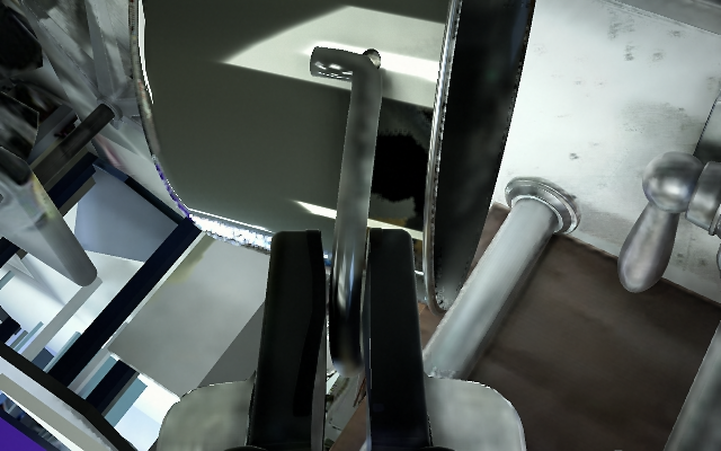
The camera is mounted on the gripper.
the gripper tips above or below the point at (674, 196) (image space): below
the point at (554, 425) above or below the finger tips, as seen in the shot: below
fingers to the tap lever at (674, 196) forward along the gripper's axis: 5.9 in
